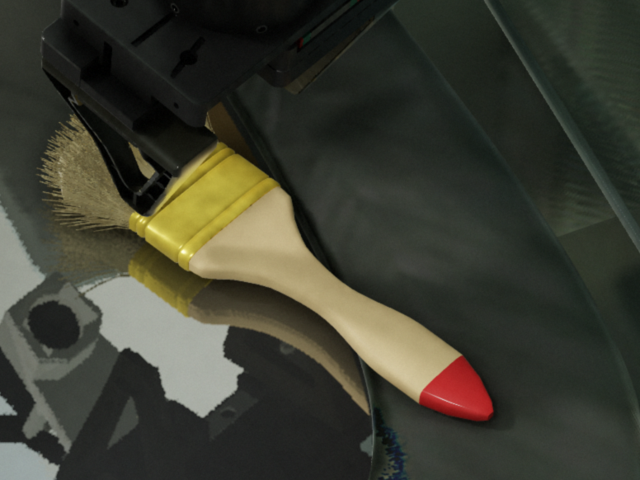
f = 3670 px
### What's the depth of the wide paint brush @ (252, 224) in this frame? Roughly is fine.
1.3 metres.

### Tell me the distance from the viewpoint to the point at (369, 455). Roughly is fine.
1.2 metres.

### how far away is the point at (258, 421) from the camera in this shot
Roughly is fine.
1.2 metres.

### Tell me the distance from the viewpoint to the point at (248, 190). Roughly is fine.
1.3 metres.

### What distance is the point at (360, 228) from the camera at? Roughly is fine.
1.3 metres.

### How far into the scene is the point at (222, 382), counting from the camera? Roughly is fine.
1.3 metres.

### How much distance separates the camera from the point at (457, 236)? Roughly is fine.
1.3 metres.

